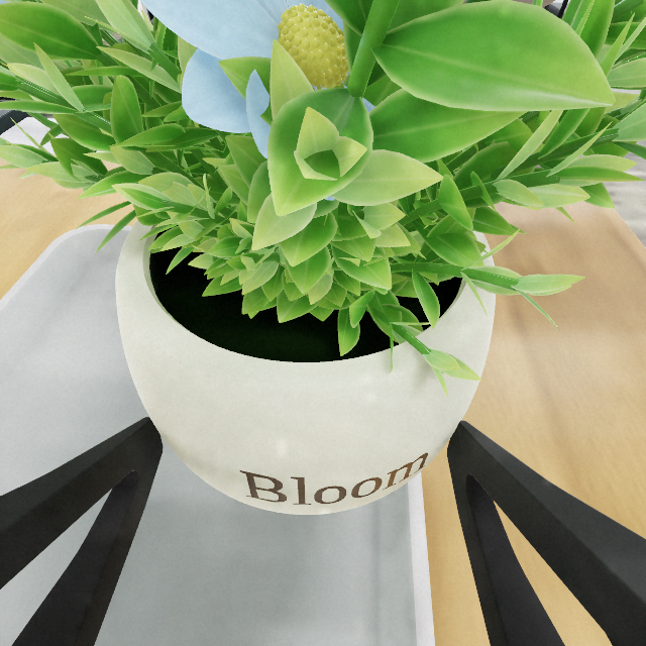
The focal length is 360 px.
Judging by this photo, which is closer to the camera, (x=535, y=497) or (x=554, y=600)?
(x=535, y=497)

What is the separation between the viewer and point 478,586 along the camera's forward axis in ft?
0.29

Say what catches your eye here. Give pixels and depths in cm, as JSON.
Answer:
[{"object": "potted plant", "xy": [232, 142], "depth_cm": 5.1}]

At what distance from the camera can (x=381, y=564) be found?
0.16m

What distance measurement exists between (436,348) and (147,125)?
0.08 m

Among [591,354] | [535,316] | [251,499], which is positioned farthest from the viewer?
[535,316]

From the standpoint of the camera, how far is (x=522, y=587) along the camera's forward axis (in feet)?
0.27

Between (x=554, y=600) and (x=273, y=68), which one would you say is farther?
(x=554, y=600)

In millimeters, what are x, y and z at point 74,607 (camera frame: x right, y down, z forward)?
(-56, 64, 81)

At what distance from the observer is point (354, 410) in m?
0.07

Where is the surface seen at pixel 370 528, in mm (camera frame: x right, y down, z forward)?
(23, 99, 173)

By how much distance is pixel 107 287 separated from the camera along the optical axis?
0.903 feet

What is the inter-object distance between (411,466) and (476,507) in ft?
0.07

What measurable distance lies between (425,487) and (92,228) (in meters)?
0.30

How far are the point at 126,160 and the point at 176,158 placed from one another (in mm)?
14

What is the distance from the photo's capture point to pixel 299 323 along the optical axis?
0.304ft

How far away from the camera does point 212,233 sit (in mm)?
80

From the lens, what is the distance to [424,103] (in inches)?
1.62
